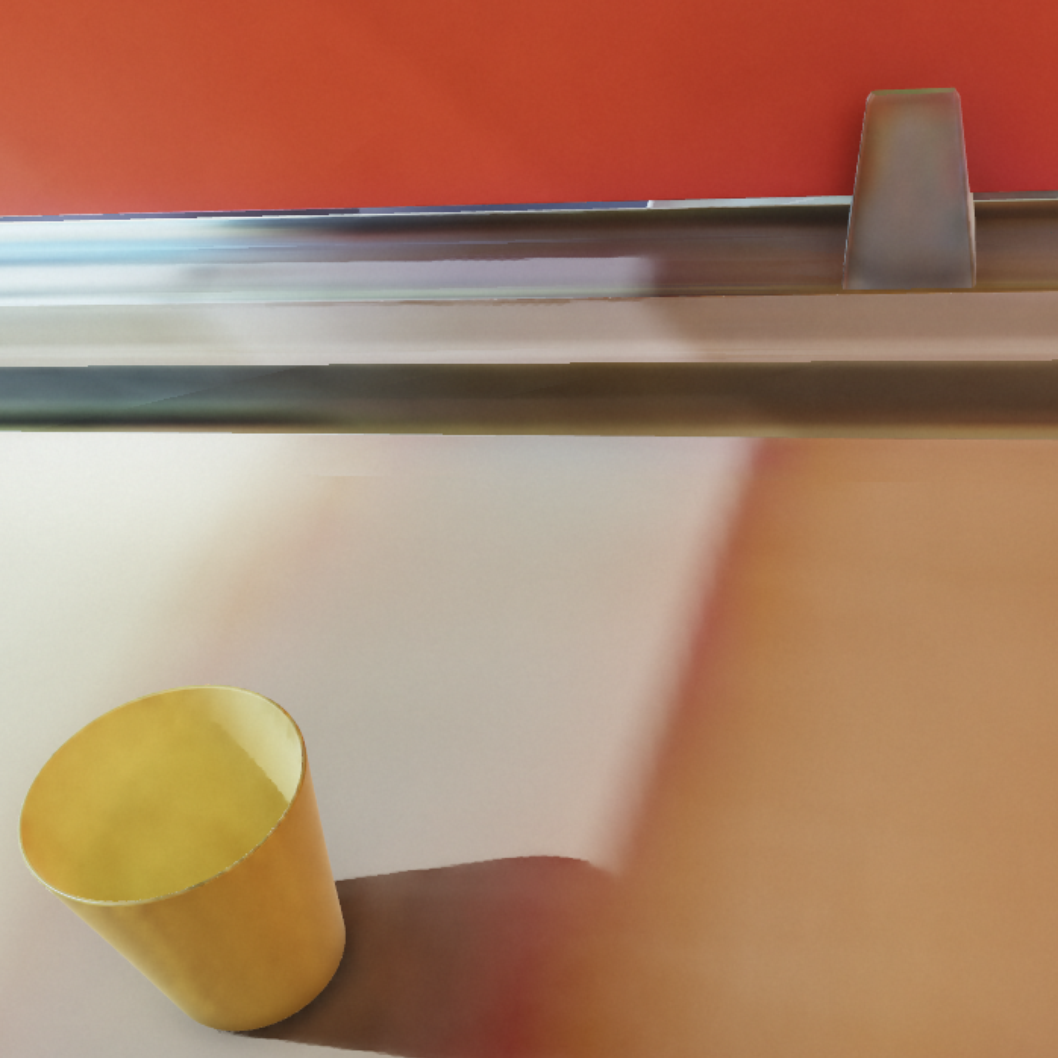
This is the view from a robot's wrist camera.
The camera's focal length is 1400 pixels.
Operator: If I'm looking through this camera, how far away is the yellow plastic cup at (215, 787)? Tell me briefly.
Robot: The range from the camera to the yellow plastic cup at (215, 787) is 41.5 centimetres.
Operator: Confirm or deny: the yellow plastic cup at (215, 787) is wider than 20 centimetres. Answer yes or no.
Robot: no
